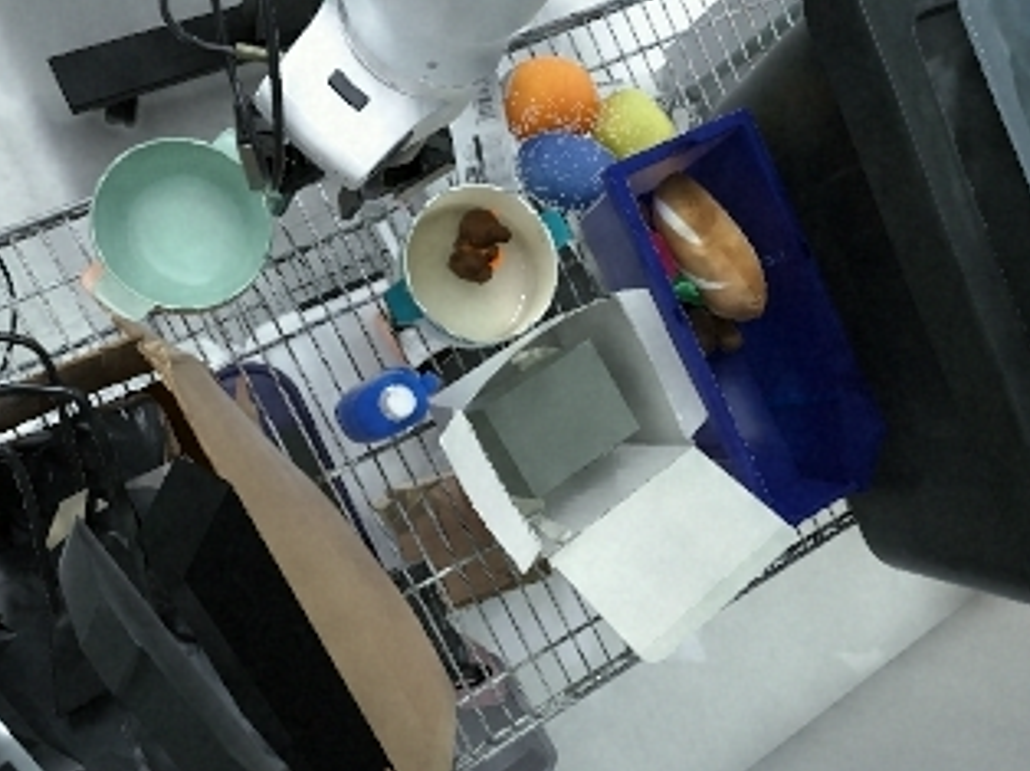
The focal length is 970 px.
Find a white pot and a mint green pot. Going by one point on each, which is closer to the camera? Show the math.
White pot: pixel (460, 306), depth ≈ 80.9 cm
Mint green pot: pixel (185, 214), depth ≈ 71.2 cm
Depths: 71.2 < 80.9
Closer: mint green pot
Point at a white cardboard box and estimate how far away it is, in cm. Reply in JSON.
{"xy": [588, 451], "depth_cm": 74.4}
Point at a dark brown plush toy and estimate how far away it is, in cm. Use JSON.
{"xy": [477, 250], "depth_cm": 78.7}
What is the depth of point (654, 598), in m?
0.656
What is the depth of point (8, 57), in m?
1.358
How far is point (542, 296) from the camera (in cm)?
79.5
